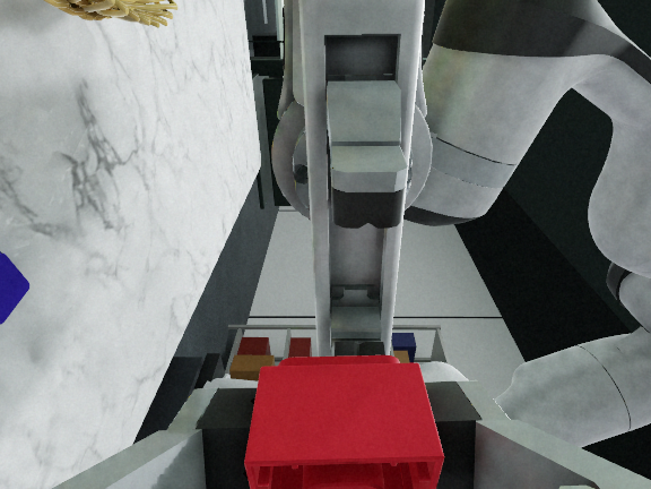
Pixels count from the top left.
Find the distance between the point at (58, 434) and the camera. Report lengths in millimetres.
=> 262 millimeters
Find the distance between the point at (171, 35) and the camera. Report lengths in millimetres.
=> 438 millimeters
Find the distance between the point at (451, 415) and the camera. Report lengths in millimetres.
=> 69 millimeters
